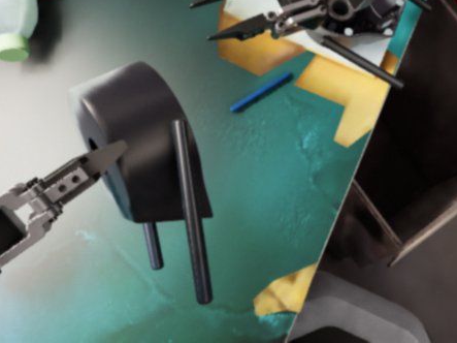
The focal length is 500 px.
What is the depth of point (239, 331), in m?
0.65
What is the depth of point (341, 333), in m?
1.09
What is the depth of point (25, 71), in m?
0.70
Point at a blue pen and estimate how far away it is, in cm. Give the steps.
Position in the image: (243, 101)
Opposite edges: (230, 110), (291, 72)
Apparent size = √((291 - 230)² + (110 - 72)²) = 72 px
True size ≈ 10.7 cm
Distance = focal length · true size / apparent size = 500 · 10.7 / 72 = 74.3 cm
